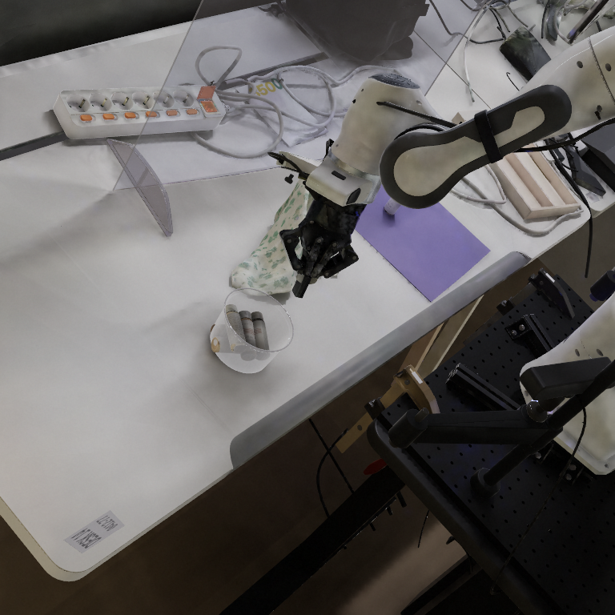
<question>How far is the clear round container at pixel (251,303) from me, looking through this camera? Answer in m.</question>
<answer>That's 1.78 m.</answer>
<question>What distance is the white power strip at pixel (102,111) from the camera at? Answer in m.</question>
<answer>Estimated at 1.90 m.</answer>
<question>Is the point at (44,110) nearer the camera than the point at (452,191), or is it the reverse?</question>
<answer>The point at (44,110) is closer to the camera.</answer>
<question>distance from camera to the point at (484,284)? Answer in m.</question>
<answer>Roughly 2.21 m.</answer>
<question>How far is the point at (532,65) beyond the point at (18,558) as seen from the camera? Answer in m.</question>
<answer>Something like 0.62 m.</answer>
